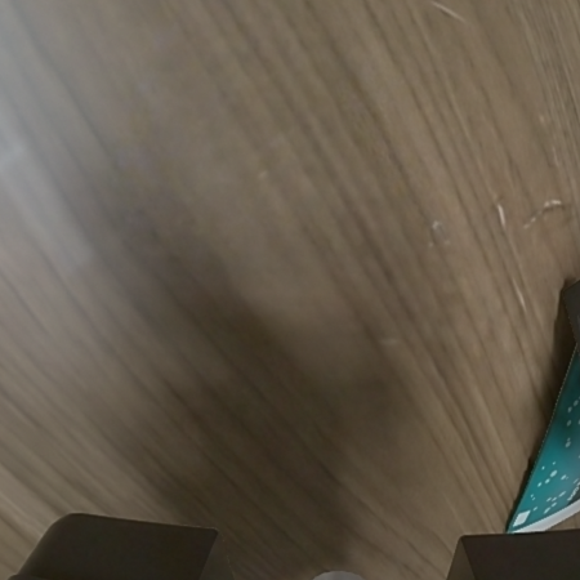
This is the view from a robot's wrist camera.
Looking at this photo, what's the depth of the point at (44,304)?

About 10.7 cm.

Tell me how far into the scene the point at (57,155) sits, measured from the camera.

Estimated at 10.0 cm.

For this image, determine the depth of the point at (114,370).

Its depth is about 11.6 cm.

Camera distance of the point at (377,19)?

It's 11.6 cm away.

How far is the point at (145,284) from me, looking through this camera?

The depth is 11.4 cm.

